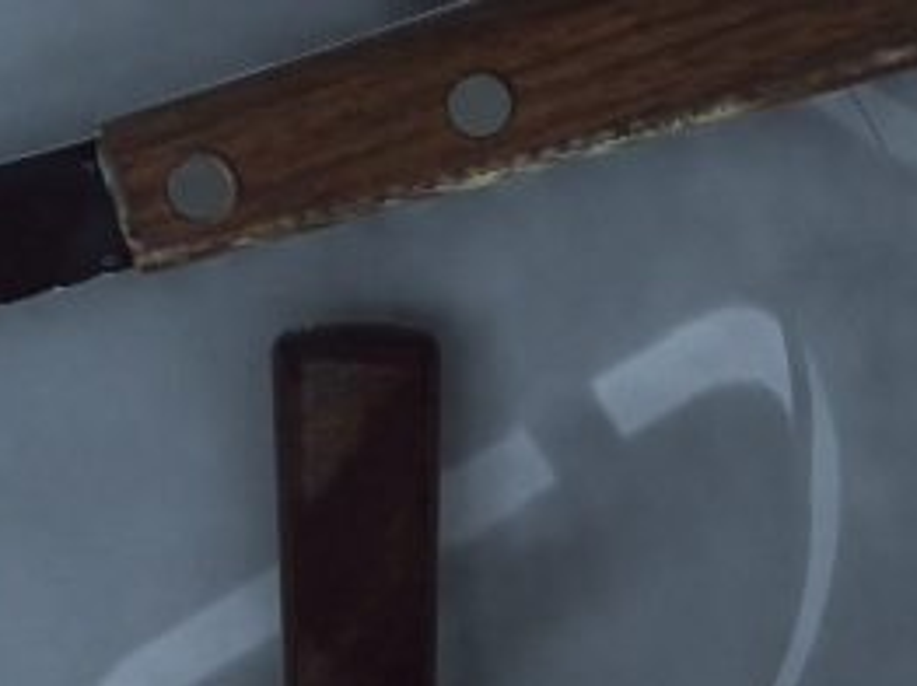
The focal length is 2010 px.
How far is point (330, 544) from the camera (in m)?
0.213
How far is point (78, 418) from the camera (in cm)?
22.0
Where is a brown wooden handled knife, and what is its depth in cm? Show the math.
Pixel: (299, 138)
Edges: (239, 73), (283, 237)
Apparent size = √((283 − 239)² + (237 − 73)²) = 170 px
Real size ≈ 1.6 cm
Depth = focal length × real size / apparent size = 2010 × 1.6 / 170 = 18.9 cm
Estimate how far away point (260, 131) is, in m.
0.184
